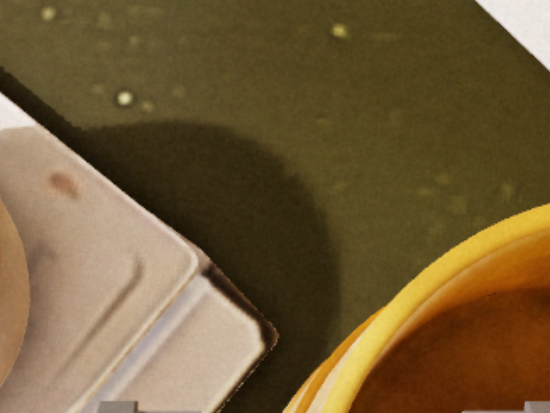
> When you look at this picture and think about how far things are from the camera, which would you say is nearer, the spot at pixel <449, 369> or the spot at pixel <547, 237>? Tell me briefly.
That would be the spot at pixel <547, 237>.
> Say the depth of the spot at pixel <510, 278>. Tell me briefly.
Around 18.4 centimeters.
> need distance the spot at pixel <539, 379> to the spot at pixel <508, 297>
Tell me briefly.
Around 1.3 centimeters, point to point.
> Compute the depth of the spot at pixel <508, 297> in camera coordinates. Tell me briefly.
Somewhere near 19.4 centimeters.
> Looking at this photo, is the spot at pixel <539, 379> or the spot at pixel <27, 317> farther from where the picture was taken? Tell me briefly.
The spot at pixel <27, 317>, it's more distant.
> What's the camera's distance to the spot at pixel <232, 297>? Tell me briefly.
Somewhere near 32.0 centimeters.
